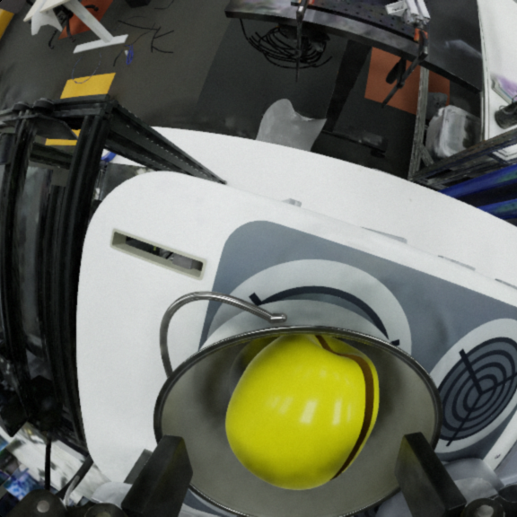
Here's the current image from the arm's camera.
(1) Camera-to-spot at <318, 514> range? [inches]
Solution: 3.8
(2) With 5 in more along my pointing direction, would I still be short of the spot at <127, 469>?
Solution: No.
(3) the spot at <213, 328> relative to the jaws, all three axes please
[inches]
Solution: 1.7 left; 1.2 up; 2.1 forward
(4) what in-plane offset gets the end effector aligned with the spot at <127, 469> in the wrist cam view
[inches]
Solution: 5.7 left; 4.6 down
(5) To line the hand up with the spot at <318, 514>, how far left or right, and how far up or down? [inches]
Solution: 0.5 right; 2.5 down
